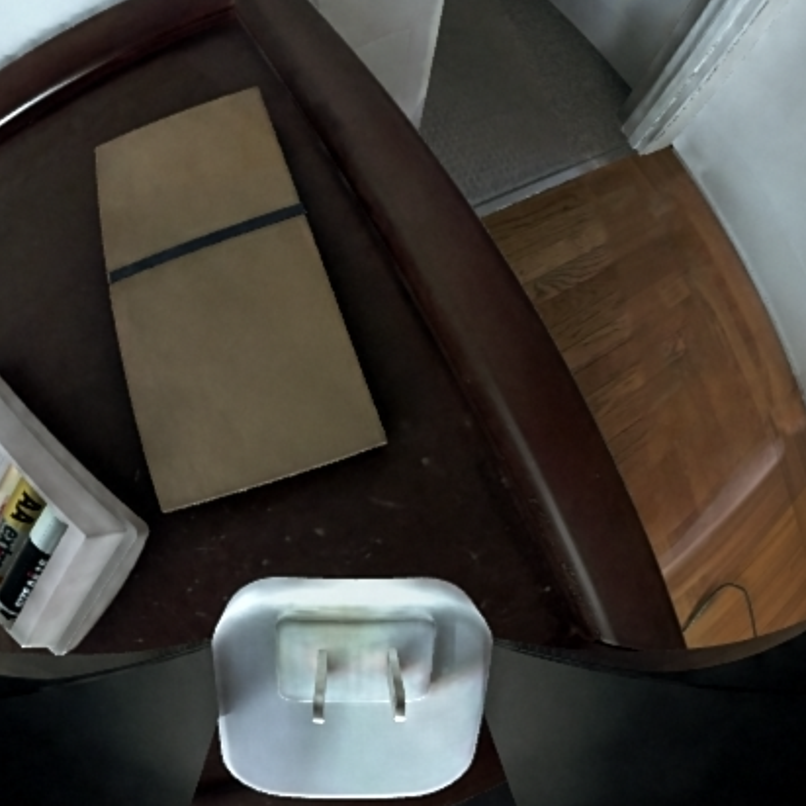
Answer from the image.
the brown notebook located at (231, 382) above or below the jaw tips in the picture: above
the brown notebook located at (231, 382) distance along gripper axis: 75 mm
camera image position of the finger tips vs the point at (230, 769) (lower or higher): higher
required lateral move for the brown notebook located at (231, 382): left
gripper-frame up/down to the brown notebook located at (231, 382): up: 43 mm
